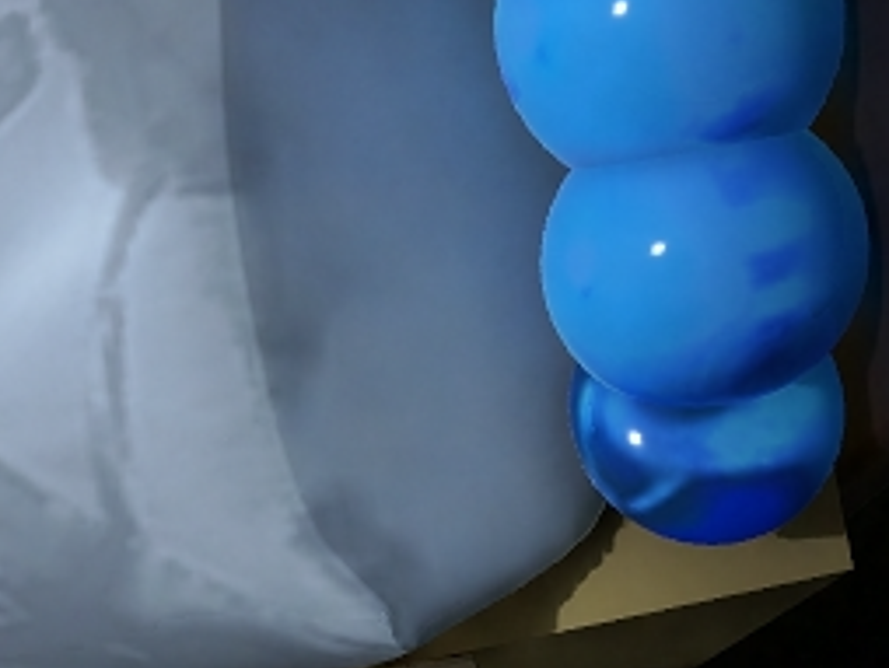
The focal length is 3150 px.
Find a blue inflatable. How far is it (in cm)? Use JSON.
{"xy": [691, 50], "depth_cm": 113.8}
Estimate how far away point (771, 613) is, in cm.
139.3
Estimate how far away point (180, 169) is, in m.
1.161
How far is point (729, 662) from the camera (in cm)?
216.4
